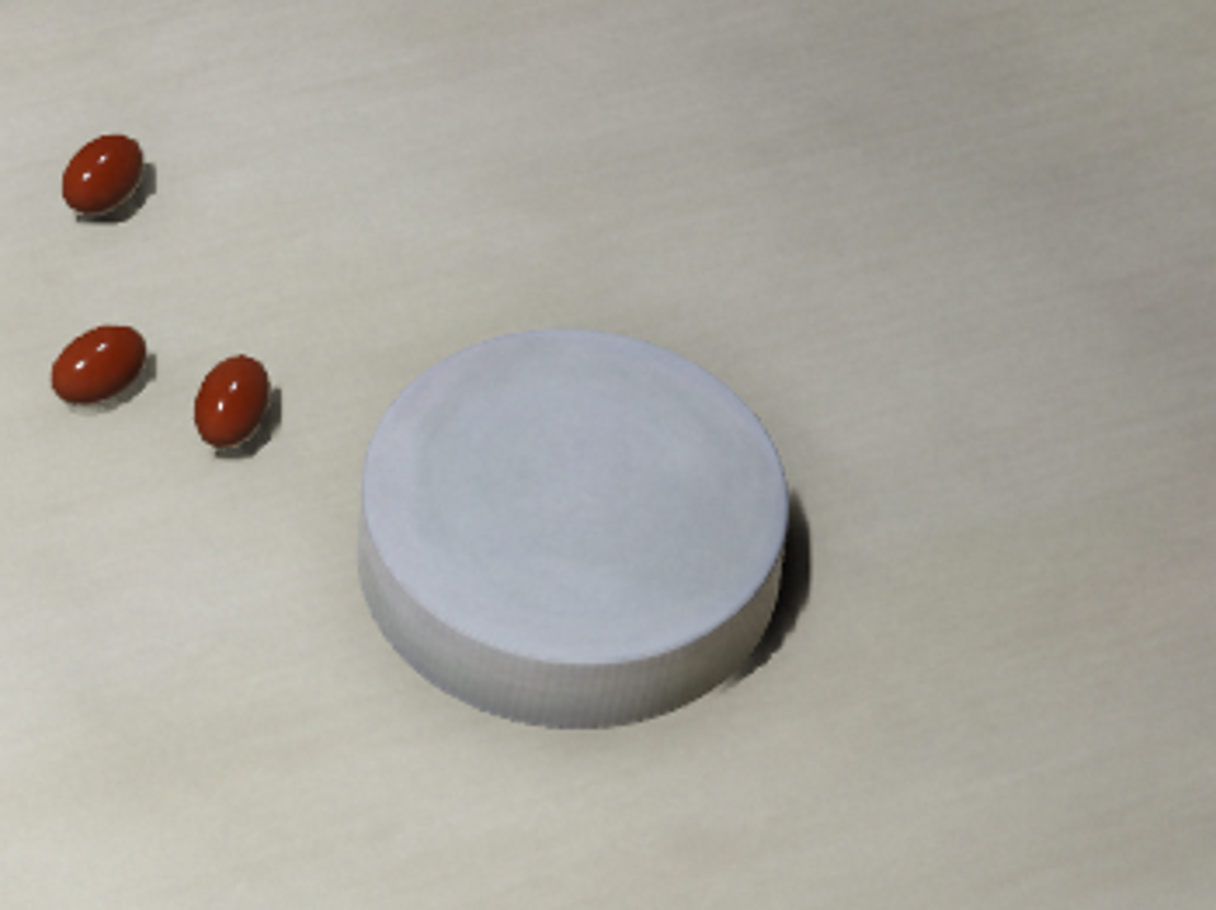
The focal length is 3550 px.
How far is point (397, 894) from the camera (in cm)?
30.9
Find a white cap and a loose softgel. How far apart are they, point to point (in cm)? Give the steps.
White cap: at (637, 540), depth ≈ 32.4 cm
Loose softgel: at (116, 178), depth ≈ 35.6 cm
Offset in the image plane ≈ 6.2 cm
Depth offset = 35.6 − 32.4 = 3.2 cm
Total distance = √(offset in the image plane² + depth offset²) = √(6.2² + 3.2²) = 7.0 cm
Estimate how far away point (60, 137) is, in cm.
36.6
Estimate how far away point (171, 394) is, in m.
0.345
